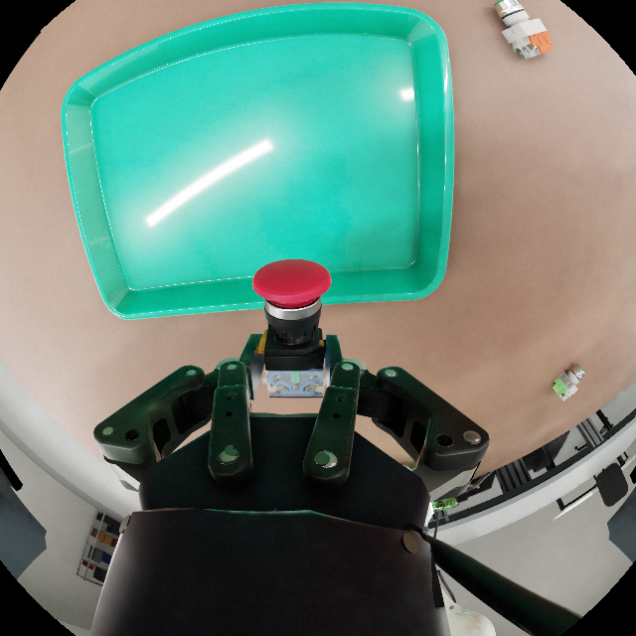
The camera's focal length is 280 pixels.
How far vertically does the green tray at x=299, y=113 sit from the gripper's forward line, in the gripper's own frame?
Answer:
up 6.5 inches
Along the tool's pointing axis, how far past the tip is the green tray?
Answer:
about 2.7 inches
